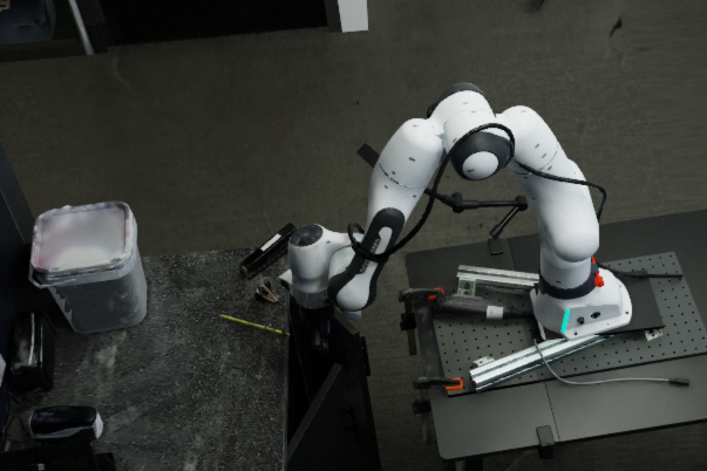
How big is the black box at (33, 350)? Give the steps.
Physical size ≈ 19.2 cm
Endpoints: (31, 394), (36, 309)
Size in the image = √((36 − 31)² + (394 − 309)²) = 85 px
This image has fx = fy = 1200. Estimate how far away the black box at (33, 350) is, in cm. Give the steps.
Distance from the camera = focal length × physical size ÷ size in the image = 1200 × 19.2 ÷ 85 = 271.1 cm
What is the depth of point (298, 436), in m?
2.630
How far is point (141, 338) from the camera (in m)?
2.786
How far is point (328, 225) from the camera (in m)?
4.185
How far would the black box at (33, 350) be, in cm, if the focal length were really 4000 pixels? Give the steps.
Distance from the camera = focal length × physical size ÷ size in the image = 4000 × 19.2 ÷ 85 = 903.5 cm
